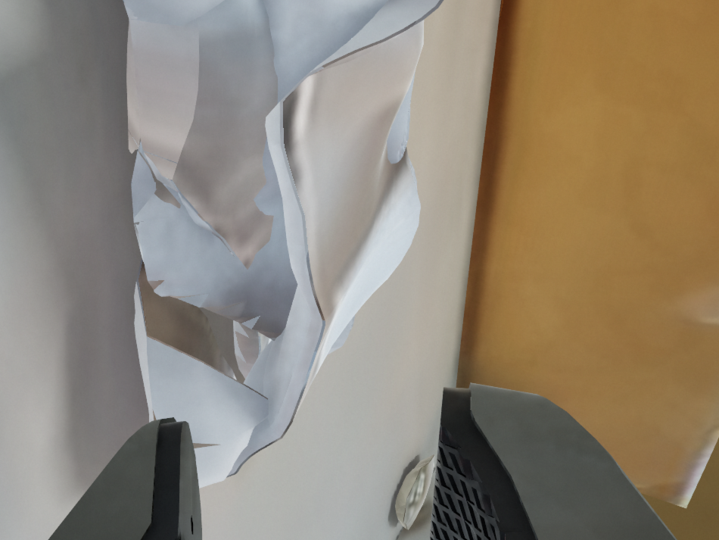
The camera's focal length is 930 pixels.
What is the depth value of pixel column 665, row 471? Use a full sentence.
Pixel column 665, row 471 sits 40.1 centimetres from the camera.
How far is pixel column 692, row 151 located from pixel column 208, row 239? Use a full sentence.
From pixel column 692, row 151 to pixel column 208, row 239 it is 21.1 centimetres.
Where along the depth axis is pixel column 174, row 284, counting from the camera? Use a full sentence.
In camera coordinates, pixel column 174, row 284 has a depth of 12.8 centimetres.
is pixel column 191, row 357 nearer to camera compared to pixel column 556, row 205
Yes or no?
Yes.
